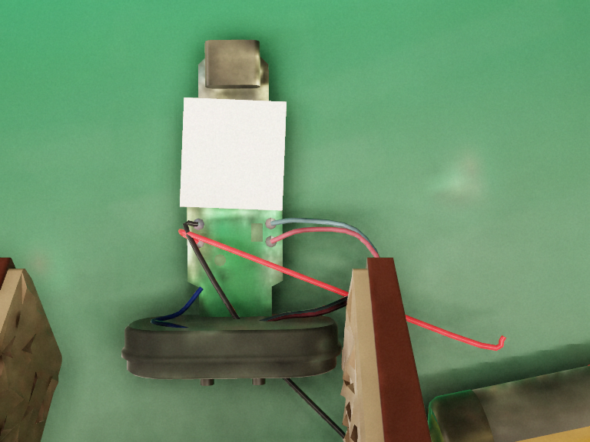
Input: Length of the straight line joining point column 77, row 41 and the white paper at column 237, row 159?
Output: Somewhere around 3.6 centimeters.
Input: Give the depth of the green circuit board at column 229, row 241 relative to the camera.
Output: Estimated at 11.8 centimeters.
Input: Say which is nearer to the lens: point column 3, row 410 or point column 266, row 430.
Output: Should be point column 3, row 410.
Input: Would the white paper at column 237, row 159 be more than 5 centimeters from the camera in this shot? (Y/N)
Output: Y
Input: Any idea how far the green circuit board at column 229, row 241 is from point column 3, row 410?
Output: I get 4.4 centimeters.
Input: Estimate how far point column 571, row 123 lies from point column 568, row 273 in the physical scene.
Output: Around 2.6 centimeters.
